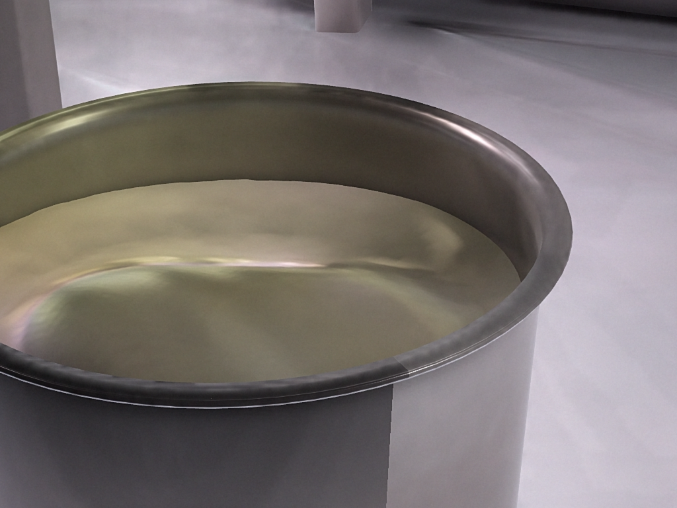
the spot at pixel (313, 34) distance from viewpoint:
0.77 metres
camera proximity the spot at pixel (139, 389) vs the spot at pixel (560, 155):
the spot at pixel (139, 389)
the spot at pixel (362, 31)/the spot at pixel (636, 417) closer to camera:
the spot at pixel (636, 417)
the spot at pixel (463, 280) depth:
0.39 metres
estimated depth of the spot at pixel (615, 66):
0.73 metres
